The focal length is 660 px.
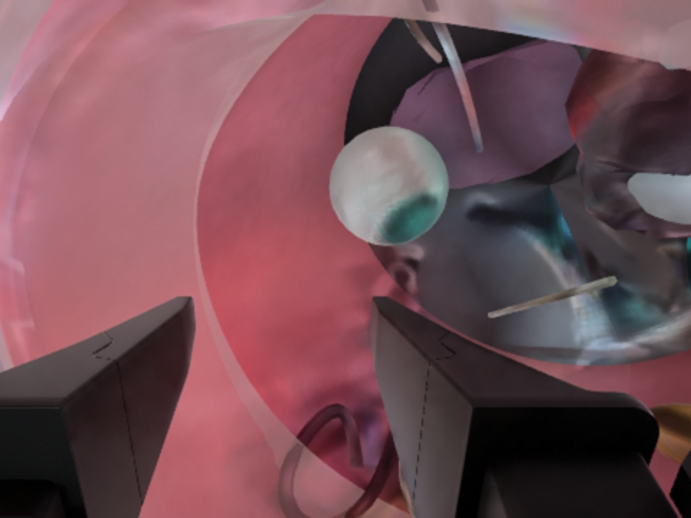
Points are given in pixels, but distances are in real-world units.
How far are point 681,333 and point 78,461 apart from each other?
8.56 inches

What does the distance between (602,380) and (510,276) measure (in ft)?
0.170

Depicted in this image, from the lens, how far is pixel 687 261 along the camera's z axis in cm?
22.5

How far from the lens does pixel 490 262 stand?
265mm

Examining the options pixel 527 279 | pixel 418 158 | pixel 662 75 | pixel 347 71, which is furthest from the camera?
pixel 527 279

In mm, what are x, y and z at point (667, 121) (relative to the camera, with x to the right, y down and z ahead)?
(74, -32, 158)

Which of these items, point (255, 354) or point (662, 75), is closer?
point (662, 75)

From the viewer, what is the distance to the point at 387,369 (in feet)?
0.491

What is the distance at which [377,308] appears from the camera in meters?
0.157

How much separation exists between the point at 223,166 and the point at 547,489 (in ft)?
0.452

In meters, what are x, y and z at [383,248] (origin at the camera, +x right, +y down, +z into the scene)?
(0.016, -0.005, 0.284)

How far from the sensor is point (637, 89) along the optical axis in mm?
164

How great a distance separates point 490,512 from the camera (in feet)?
0.338

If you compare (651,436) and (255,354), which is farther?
(255,354)

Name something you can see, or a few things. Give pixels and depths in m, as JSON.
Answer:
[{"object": "small white ball", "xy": [379, 179], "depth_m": 0.216}]

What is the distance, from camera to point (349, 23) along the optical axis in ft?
0.670

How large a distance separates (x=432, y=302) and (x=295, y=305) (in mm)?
68

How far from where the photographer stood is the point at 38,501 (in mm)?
98
